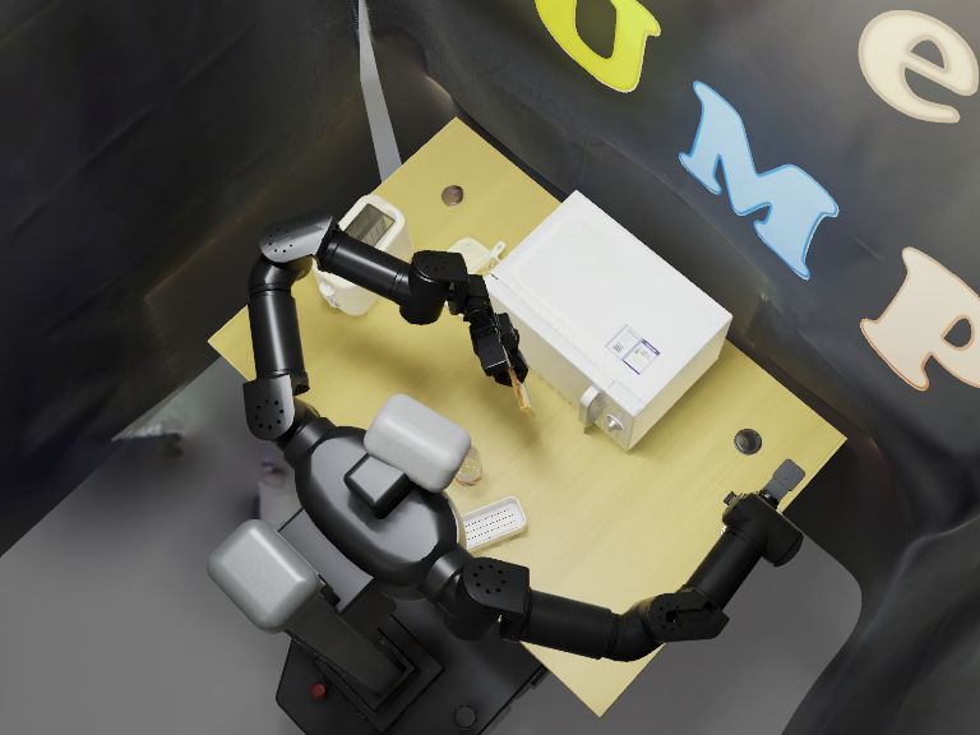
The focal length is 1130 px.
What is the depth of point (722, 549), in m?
1.913
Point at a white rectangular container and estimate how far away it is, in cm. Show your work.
Location: (495, 526)
Edges: (485, 506), (499, 540)
Span in pixels = √((499 − 485)² + (540 − 506)²) = 37 px
Real span ≈ 7.8 cm
Depth = focal length × real span ÷ span in pixels = 1130 × 7.8 ÷ 37 = 238.2 cm
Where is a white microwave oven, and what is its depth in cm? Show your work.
Location: (639, 306)
Edges: (523, 241), (682, 394)
Span in pixels = √((682 − 523)² + (394 − 241)²) = 221 px
Real span ≈ 46.8 cm
Depth = focal length × real span ÷ span in pixels = 1130 × 46.8 ÷ 221 = 239.3 cm
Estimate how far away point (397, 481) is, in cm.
175.6
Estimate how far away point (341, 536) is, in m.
1.820
